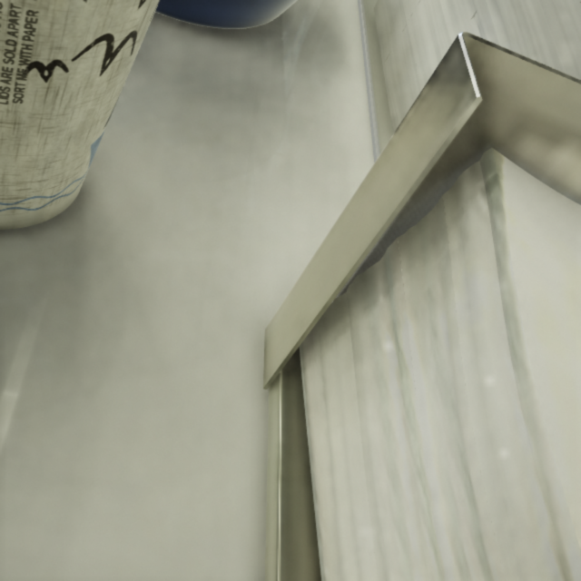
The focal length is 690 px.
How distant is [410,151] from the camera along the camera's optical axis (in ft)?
0.490

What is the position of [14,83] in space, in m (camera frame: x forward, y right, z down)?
(0.158, -0.063, -0.047)

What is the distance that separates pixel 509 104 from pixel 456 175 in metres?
0.022

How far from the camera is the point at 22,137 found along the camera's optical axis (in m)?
0.173

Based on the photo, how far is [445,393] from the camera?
0.473 feet

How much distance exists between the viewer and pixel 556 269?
0.490 ft

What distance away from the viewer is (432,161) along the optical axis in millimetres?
139

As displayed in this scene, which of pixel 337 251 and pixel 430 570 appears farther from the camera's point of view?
pixel 337 251

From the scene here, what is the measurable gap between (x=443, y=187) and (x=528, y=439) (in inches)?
3.07

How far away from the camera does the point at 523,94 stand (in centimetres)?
15.4

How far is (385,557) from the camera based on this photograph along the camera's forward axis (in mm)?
145

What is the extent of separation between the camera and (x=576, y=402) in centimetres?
12.4

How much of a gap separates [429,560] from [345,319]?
7.6 centimetres

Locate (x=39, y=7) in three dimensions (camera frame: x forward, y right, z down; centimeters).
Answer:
(14.3, -5.2, -5.8)

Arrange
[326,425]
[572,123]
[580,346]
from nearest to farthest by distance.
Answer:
[580,346] < [572,123] < [326,425]

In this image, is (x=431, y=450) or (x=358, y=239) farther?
(x=358, y=239)

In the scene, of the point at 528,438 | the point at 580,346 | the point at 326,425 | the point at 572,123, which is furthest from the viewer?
the point at 326,425

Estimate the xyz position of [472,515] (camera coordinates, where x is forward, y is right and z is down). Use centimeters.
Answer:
(12.5, 3.3, 4.1)

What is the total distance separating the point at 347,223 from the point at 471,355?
0.051 meters

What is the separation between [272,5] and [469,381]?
231mm

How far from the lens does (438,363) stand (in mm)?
150

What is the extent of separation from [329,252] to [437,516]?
7.4 cm

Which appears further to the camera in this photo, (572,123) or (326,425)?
(326,425)
